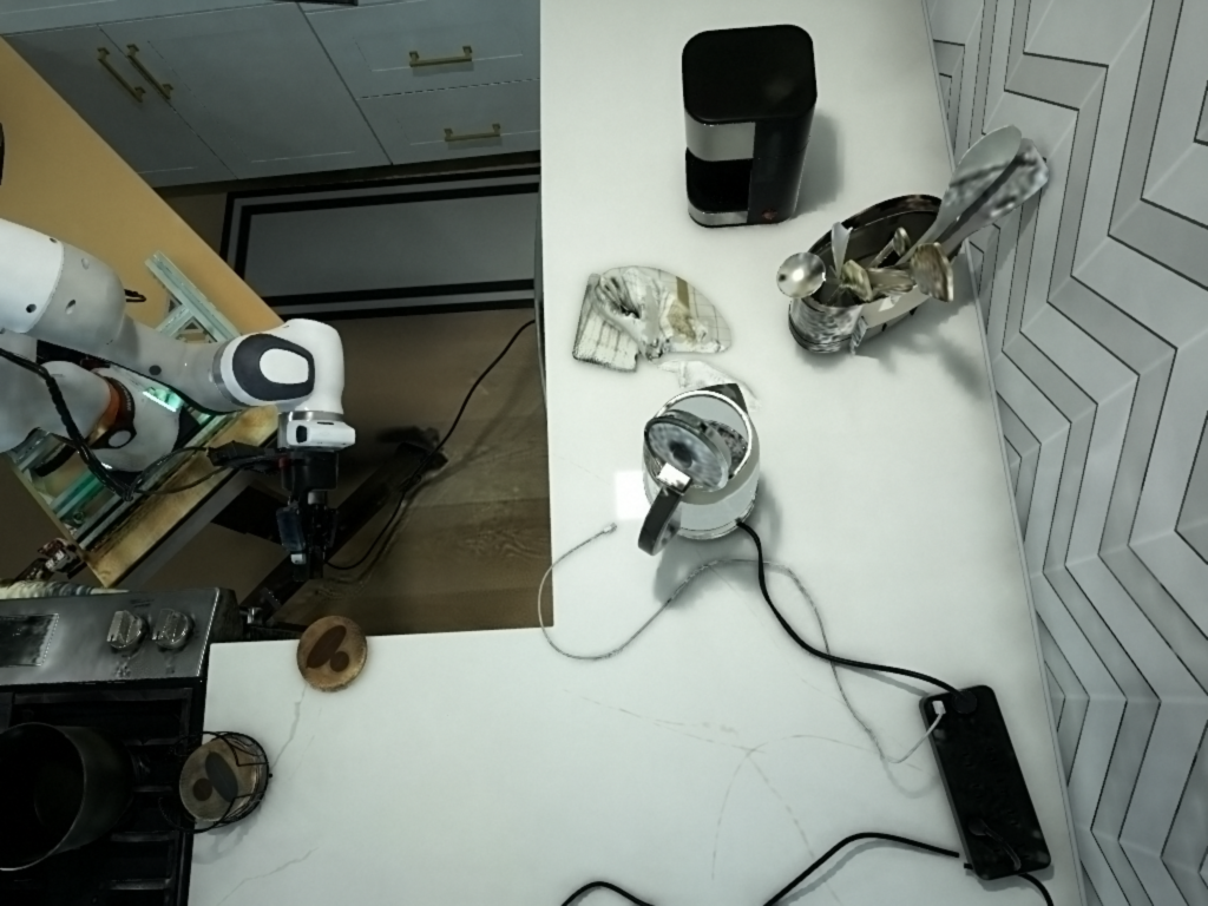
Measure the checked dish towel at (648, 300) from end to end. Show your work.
True size ≈ 18.0 cm
Edges: (615, 267), (699, 351)
Apparent size = sqrt((699 - 615)^2 + (351 - 267)^2) = 119 px
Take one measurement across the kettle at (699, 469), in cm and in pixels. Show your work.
True size ≈ 14.1 cm
Edges: (641, 467), (759, 472)
Apparent size = sqrt((759 - 641)^2 + (472 - 467)^2) = 118 px
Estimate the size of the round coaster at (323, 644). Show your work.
True size ≈ 10.1 cm
Edges: (305, 679), (358, 626)
Apparent size = sqrt((358 - 305)^2 + (679 - 626)^2) = 75 px
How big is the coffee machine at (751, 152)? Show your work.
True size ≈ 28.0 cm
Edges: (747, 27), (754, 225)
Apparent size = sqrt((754 - 747)^2 + (225 - 27)^2) = 198 px
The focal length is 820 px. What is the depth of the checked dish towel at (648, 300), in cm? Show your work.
Depth = focal length * true size / apparent size = 820 * 18.0 / 119 = 124.0 cm
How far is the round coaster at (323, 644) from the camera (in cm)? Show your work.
Depth = focal length * true size / apparent size = 820 * 10.1 / 75 = 110.4 cm
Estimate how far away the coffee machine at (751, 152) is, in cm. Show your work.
Depth = focal length * true size / apparent size = 820 * 28.0 / 198 = 116.0 cm
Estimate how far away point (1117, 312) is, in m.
0.820
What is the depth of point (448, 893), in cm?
105.3
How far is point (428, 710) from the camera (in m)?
1.118
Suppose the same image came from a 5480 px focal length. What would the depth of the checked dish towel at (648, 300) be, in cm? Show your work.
Depth = focal length * true size / apparent size = 5480 * 18.0 / 119 = 828.9 cm
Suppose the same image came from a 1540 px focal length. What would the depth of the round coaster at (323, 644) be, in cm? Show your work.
Depth = focal length * true size / apparent size = 1540 * 10.1 / 75 = 207.4 cm
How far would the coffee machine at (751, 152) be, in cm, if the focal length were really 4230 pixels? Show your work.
Depth = focal length * true size / apparent size = 4230 * 28.0 / 198 = 598.2 cm
